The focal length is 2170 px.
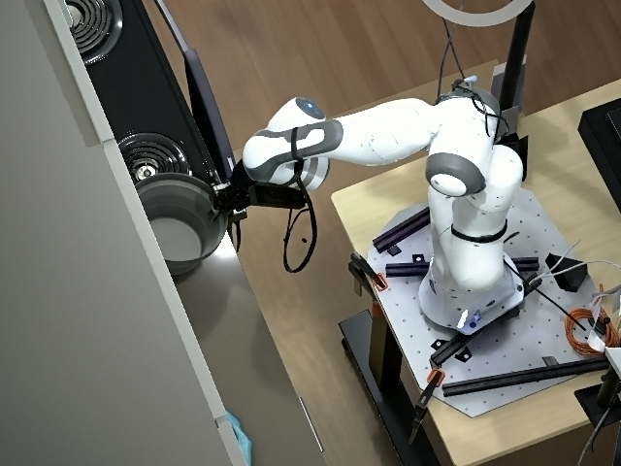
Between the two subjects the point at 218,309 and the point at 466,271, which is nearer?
the point at 466,271

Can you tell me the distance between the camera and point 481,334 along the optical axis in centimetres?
463.4

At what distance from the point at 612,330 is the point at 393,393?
86.3 centimetres

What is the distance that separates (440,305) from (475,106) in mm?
654

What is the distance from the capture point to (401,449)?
5.280 metres

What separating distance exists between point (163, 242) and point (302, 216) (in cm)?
114.4

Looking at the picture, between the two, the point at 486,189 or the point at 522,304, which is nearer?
the point at 486,189

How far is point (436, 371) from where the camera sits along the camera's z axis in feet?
15.057

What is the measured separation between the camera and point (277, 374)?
447.6 cm

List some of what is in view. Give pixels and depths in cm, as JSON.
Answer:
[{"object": "cabinet door", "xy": [171, 294], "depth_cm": 306.9}]

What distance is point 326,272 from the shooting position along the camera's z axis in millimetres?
5570

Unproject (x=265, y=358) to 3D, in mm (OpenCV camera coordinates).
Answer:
(-93, 260, 4489)

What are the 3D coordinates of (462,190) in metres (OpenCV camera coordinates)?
(0.278, -0.077, 3.985)

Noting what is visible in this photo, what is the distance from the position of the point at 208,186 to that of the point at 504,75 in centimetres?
66.7

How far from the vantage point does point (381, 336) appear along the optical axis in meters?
5.046

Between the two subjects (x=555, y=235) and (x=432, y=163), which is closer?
(x=432, y=163)

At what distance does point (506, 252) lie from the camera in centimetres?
471.4

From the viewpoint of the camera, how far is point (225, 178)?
4764 millimetres
